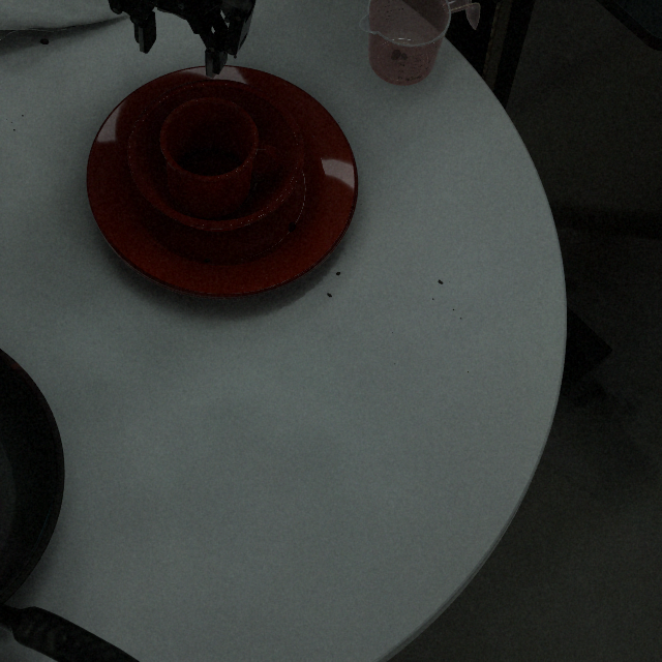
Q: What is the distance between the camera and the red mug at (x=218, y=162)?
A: 1.81 meters
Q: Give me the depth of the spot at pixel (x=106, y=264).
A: 1.77 meters
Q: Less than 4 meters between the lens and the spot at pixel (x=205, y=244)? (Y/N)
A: Y
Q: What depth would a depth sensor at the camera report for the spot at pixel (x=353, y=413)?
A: 1.72 meters
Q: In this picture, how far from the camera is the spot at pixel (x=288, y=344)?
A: 1.75 meters
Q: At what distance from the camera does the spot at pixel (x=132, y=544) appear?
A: 1.65 meters
